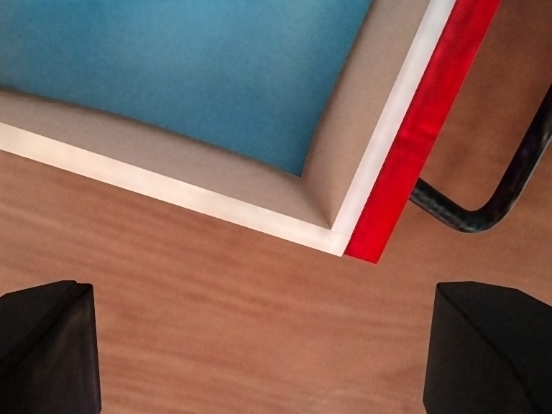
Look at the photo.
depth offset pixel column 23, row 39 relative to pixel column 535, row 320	2.5 inches
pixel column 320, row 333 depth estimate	9.1 inches
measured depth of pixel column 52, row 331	2.5 inches
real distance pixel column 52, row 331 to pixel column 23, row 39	3.5 inches
